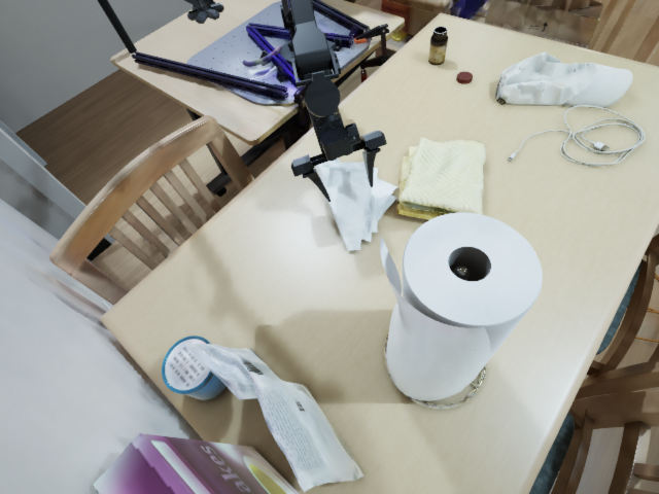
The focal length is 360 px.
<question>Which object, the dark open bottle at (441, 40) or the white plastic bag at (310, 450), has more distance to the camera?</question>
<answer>dark open bottle</answer>
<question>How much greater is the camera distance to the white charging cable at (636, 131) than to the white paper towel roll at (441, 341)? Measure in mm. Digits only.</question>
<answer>423</answer>
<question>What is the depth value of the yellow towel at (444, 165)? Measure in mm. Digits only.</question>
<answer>771</answer>
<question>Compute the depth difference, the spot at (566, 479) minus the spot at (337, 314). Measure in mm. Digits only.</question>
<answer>105</answer>
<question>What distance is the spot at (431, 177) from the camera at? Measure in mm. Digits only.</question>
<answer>759</answer>
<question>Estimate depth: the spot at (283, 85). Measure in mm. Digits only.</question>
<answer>1040</answer>
